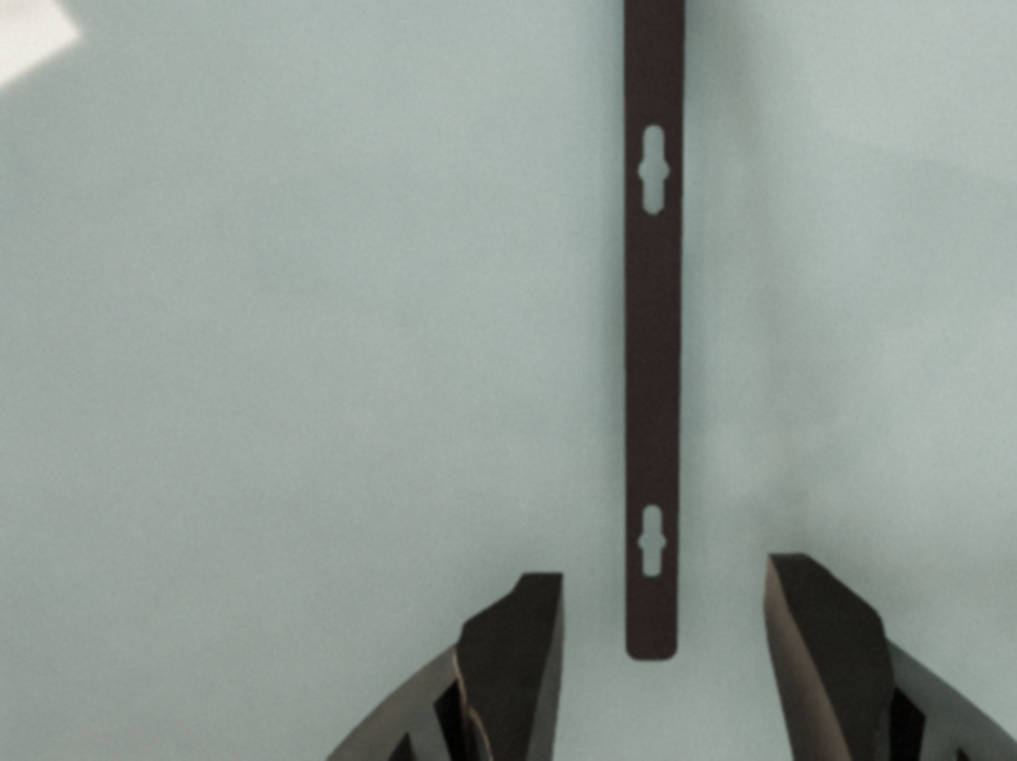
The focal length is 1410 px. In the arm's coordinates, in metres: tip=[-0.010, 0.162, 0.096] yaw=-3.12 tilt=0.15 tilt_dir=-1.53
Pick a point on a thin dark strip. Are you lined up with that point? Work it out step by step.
Thin dark strip: at (647, 420)
Spot straight below the gripper: (662, 571)
Offset right in the picture ~ -0.002 m
Offset up in the picture ~ 0.017 m
Picture right, in the arm's axes = (cos(yaw), sin(yaw)) = (cos(-3.12), sin(-3.12)) = (-1.000, -0.022)
Picture up, in the arm's axes = (-sin(yaw), cos(yaw)) = (0.022, -1.000)
Move = offset right * picture right + offset up * picture up = -0.002 * (-1.000, -0.022) + 0.017 * (0.022, -1.000) = (0.002, -0.017) m
Goal = tip + move = (-0.010, 0.162) + (0.002, -0.017) = (-0.008, 0.145) m
Distance to move = sqrt(0.002**2 + (-0.017)**2) = 0.017 m
Lined up (within 0.02 m)? 0.017 < 0.02, so yes
